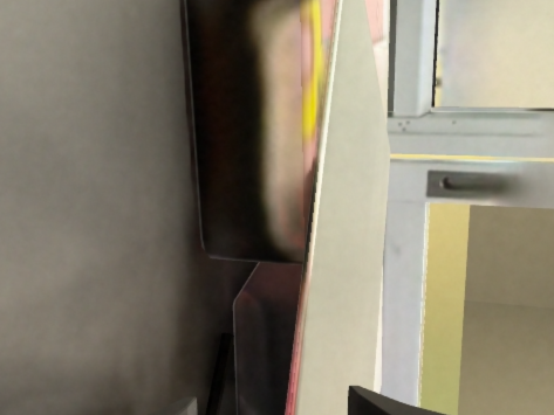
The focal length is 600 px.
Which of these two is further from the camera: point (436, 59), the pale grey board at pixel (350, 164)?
point (436, 59)
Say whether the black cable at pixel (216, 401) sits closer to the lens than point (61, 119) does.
no
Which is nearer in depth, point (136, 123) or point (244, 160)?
point (136, 123)
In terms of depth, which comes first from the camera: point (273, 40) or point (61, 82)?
point (61, 82)
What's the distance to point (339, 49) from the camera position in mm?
approx. 198 millimetres
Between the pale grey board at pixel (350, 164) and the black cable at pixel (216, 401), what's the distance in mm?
approx. 102 millimetres
